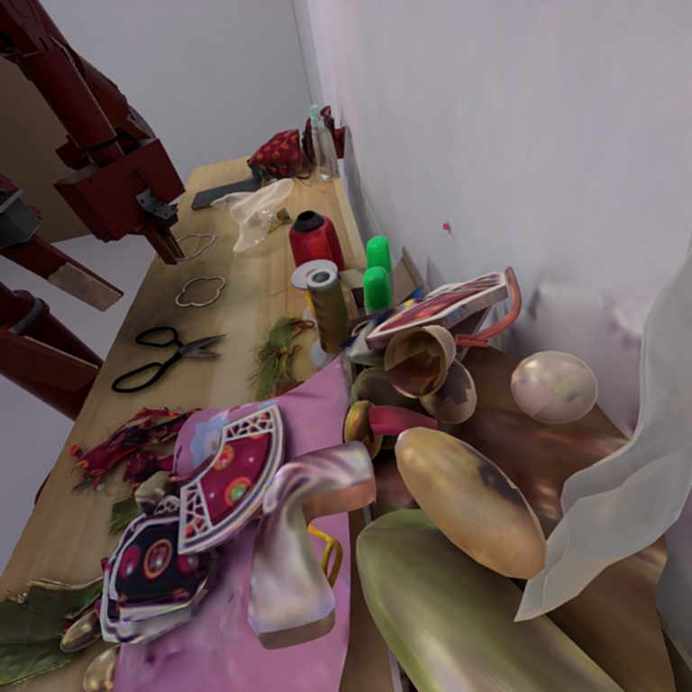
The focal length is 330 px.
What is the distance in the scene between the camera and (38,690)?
9.10 inches

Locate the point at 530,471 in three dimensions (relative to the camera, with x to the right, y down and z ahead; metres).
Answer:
(0.082, 0.056, 0.145)

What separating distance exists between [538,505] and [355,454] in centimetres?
7.9

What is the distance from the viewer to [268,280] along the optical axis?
1.723ft

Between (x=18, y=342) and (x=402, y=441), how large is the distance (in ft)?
0.669

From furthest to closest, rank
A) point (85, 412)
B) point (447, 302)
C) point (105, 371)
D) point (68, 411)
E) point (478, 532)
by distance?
1. point (68, 411)
2. point (105, 371)
3. point (85, 412)
4. point (447, 302)
5. point (478, 532)

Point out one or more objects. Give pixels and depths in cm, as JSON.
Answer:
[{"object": "clear bottle", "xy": [321, 152], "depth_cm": 71.7}, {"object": "black pendant", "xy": [139, 594], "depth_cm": 20.5}, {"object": "red fan pendant", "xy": [223, 514], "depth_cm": 21.2}, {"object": "red patterned cloth", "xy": [277, 156], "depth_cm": 76.6}]

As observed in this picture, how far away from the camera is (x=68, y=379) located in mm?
199

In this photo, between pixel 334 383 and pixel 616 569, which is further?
pixel 334 383

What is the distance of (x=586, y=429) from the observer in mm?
158

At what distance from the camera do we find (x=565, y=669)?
95 millimetres

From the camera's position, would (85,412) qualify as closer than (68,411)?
Yes

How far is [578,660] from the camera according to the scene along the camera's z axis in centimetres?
9.8

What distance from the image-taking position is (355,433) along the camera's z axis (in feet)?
0.476

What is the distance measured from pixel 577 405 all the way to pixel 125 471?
1.260 feet

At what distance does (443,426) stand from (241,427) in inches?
6.18

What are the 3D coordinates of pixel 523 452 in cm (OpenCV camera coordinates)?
(8.2, 4.9, 15.1)

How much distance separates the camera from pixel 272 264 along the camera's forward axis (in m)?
0.556
